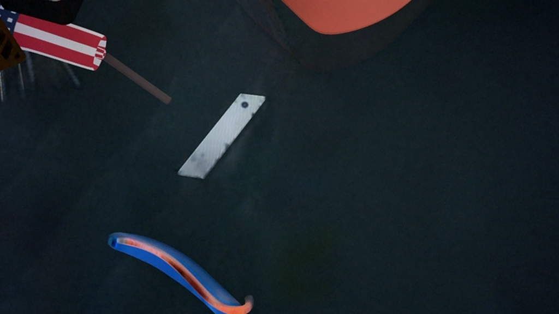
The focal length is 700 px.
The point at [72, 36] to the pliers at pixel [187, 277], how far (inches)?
6.7 inches.
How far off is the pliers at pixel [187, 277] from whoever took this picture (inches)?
17.7 inches.
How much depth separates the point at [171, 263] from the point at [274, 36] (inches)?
3.2 inches.
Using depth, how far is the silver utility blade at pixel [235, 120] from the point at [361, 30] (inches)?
4.4 inches.
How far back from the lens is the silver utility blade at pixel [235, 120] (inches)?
20.1 inches.
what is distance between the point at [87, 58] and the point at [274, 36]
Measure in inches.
6.0 inches.
